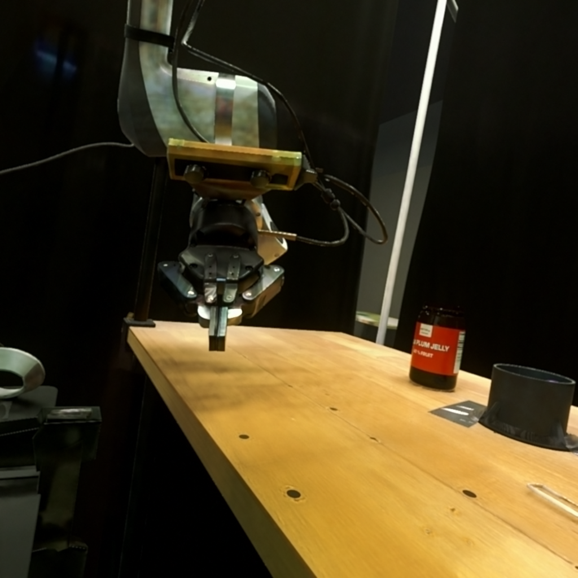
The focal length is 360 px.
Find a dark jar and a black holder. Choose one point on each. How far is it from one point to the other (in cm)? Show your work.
Dark jar: pixel (430, 358), depth: about 54.8 cm
Black holder: pixel (537, 399), depth: about 38.9 cm
Offset in the image plane: about 5.4 cm
Depth offset = 54.8 - 38.9 = 15.9 cm
Straight-line distance = sqrt(offset in the image plane^2 + depth offset^2) = sqrt(5.4^2 + 15.9^2) = 16.8 cm
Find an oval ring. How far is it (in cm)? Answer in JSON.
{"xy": [7, 356], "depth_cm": 31.3}
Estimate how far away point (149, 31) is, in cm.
37.3
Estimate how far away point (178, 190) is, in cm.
83.8
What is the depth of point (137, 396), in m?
0.836
